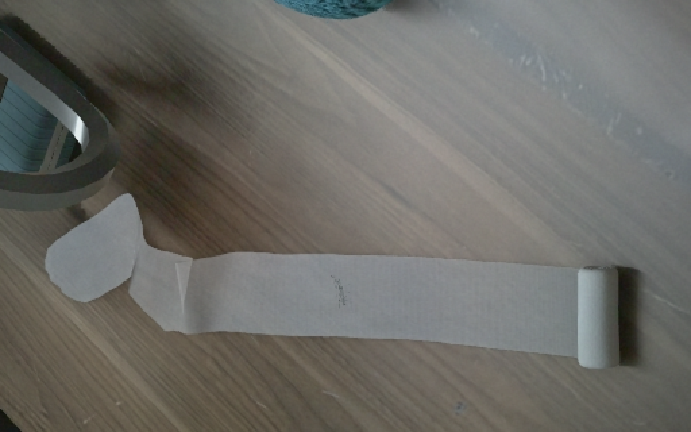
range to the white bandage at (397, 284) = 1.22 m.
the spot at (459, 58) observed depth = 1.17 m.
the spot at (560, 199) distance from lens = 1.14 m.
the spot at (10, 138)–the white bandage at (397, 284) distance = 0.31 m.
